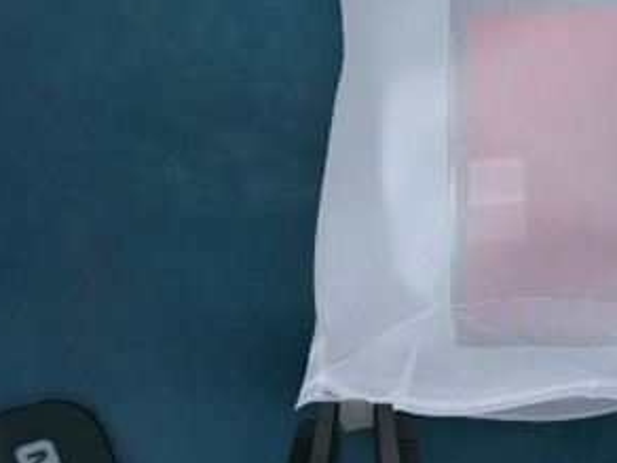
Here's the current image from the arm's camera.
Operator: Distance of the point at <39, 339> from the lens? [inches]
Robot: Approximately 8.0 inches.
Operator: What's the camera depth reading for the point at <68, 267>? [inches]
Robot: Its depth is about 7.7 inches.
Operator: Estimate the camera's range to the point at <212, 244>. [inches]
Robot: 7.3 inches.
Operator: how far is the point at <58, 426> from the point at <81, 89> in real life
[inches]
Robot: 5.2 inches
